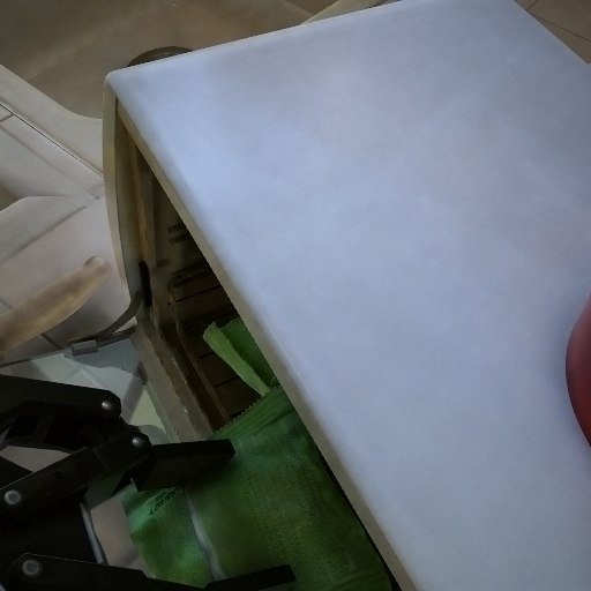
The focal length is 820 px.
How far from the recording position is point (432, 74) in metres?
0.385

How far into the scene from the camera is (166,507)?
337 mm

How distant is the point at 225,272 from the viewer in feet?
0.993

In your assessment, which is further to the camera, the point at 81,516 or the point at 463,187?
the point at 463,187

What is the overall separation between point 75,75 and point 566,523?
2.964 feet

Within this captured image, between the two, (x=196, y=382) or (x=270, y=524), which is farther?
(x=196, y=382)

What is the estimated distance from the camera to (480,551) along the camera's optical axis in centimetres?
24.1

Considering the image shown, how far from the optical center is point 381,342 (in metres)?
0.285

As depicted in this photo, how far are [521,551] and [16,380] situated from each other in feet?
0.610

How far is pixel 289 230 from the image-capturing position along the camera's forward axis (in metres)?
0.315

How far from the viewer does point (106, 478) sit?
296mm

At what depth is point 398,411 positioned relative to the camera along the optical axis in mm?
268

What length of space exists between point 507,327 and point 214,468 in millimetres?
132

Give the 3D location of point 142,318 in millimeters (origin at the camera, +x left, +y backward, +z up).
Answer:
(91, -491, -13)

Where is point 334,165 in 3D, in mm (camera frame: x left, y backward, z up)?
(-16, -340, 54)

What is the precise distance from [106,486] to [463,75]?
24.3 cm

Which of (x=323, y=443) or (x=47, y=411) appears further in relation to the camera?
(x=47, y=411)
